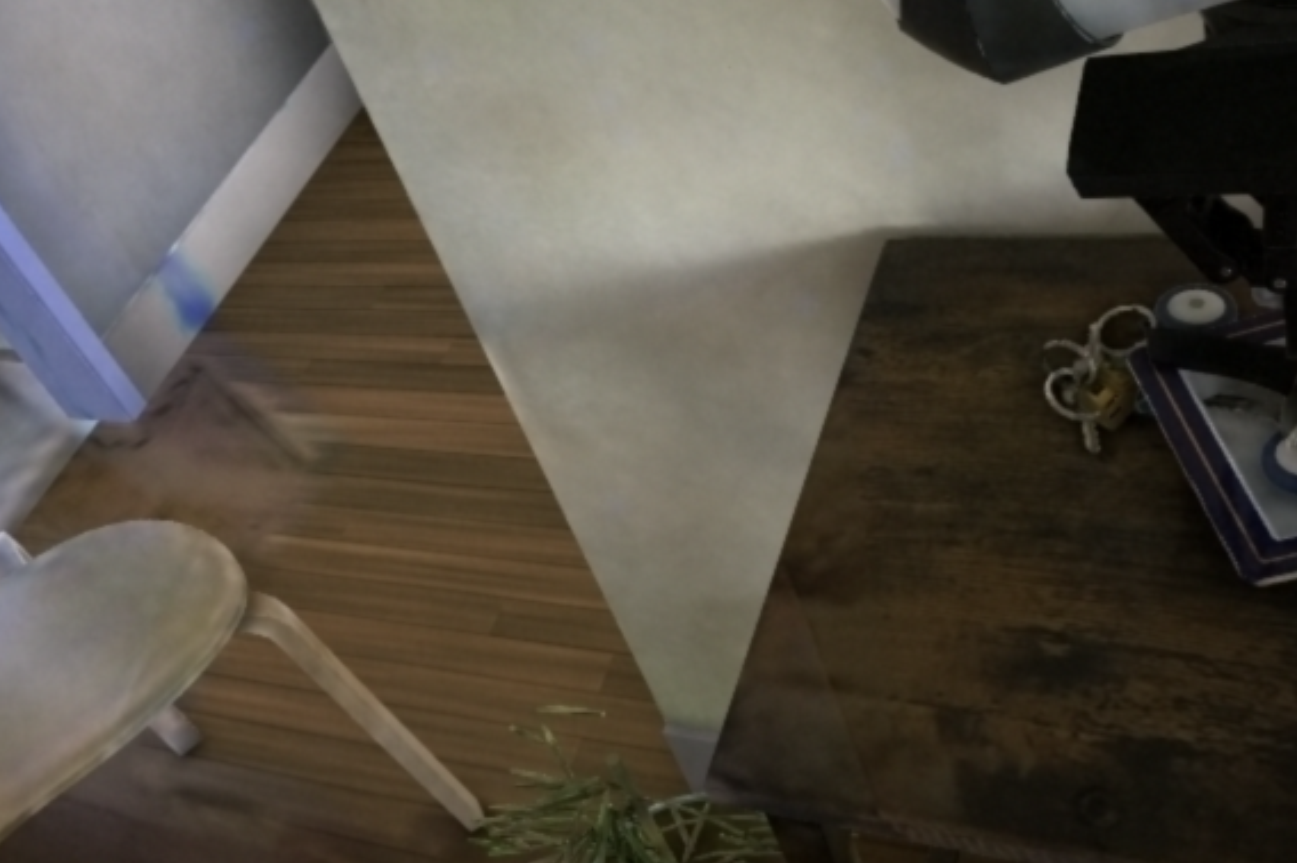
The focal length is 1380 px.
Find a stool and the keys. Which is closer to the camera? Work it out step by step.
Stool: pixel (19, 665), depth: about 118.7 cm
Keys: pixel (1090, 400), depth: about 65.7 cm
Compare the depths: 65.7 < 118.7
Closer: keys
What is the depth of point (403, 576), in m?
1.794
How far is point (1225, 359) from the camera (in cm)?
62.0
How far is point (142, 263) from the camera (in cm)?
222.6
